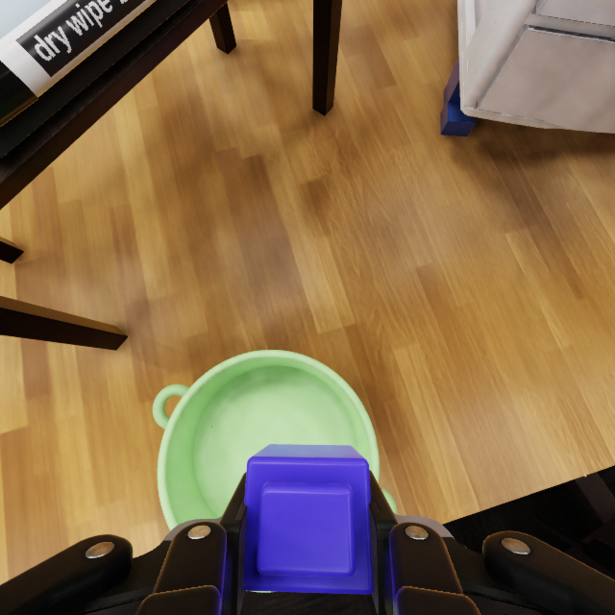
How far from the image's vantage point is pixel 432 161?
0.355 m

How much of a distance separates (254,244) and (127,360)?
17.7cm

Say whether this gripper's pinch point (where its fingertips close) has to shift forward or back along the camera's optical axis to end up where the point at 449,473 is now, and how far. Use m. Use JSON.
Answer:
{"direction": "forward", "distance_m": 0.170}

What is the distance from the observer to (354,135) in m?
0.364

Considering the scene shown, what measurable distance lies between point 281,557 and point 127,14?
0.209 m

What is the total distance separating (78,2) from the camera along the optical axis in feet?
0.390

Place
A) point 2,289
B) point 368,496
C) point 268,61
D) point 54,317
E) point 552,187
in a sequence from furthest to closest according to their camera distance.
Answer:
point 268,61, point 552,187, point 2,289, point 54,317, point 368,496

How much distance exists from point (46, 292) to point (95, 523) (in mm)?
233

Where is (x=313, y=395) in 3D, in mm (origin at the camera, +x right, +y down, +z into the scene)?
(6, 79, 271)

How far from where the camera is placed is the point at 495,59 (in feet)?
0.832

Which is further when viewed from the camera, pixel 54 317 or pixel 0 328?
pixel 54 317

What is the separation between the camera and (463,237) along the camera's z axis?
333 millimetres

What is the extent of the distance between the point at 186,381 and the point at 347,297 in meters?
0.184

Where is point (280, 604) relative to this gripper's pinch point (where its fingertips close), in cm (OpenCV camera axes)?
(-7.8, 78.1, 75.6)

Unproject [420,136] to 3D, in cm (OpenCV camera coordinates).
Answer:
(13.5, -20.4, 36.3)

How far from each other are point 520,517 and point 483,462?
92.6cm

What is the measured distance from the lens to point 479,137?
36.2cm

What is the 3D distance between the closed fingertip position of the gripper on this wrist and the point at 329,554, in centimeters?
3.7

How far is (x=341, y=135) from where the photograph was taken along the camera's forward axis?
0.364m

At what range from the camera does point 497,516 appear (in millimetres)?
912

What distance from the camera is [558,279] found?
12.66 inches

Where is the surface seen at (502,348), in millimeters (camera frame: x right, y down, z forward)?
(196, 41, 306)

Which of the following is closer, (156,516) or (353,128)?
(156,516)

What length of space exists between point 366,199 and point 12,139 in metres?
0.293

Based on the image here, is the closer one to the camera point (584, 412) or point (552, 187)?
point (584, 412)

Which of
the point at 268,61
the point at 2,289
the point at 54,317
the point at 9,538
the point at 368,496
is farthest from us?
the point at 268,61

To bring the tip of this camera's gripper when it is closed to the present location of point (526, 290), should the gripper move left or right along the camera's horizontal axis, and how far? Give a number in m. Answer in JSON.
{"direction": "right", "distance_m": 0.230}
